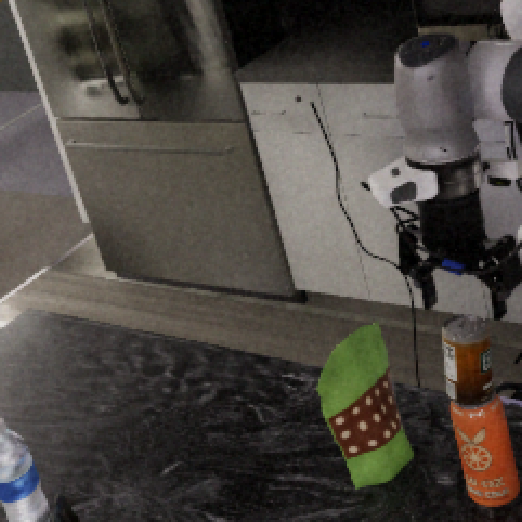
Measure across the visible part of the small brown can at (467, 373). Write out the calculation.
True size: about 11.5 cm
Opposite edges: (464, 314), (470, 406)
Apparent size = sqrt((470 - 464)^2 + (406 - 314)^2) = 92 px
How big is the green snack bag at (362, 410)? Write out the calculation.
True size: about 21.3 cm
Opposite edges: (344, 340), (381, 482)
Apparent size = sqrt((381 - 344)^2 + (482 - 340)^2) = 147 px
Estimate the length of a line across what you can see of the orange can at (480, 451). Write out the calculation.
True size: about 6.6 cm
Opposite edges: (459, 456), (511, 445)
Apparent size = sqrt((511 - 459)^2 + (456 - 445)^2) = 53 px
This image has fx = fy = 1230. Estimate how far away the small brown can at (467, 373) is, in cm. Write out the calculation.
Depth = focal length * true size / apparent size = 1230 * 11.5 / 92 = 153.8 cm
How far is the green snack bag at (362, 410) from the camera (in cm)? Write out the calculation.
Depth = focal length * true size / apparent size = 1230 * 21.3 / 147 = 178.2 cm
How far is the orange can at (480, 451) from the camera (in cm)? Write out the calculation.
Depth = focal length * true size / apparent size = 1230 * 6.6 / 53 = 153.2 cm
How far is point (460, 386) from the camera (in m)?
1.539
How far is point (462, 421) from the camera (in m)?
1.559
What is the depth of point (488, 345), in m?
1.525
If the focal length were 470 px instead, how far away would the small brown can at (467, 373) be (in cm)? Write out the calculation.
Depth = focal length * true size / apparent size = 470 * 11.5 / 92 = 58.8 cm
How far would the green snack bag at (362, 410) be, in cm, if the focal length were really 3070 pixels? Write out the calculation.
Depth = focal length * true size / apparent size = 3070 * 21.3 / 147 = 444.8 cm
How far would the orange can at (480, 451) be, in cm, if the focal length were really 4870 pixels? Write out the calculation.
Depth = focal length * true size / apparent size = 4870 * 6.6 / 53 = 606.5 cm
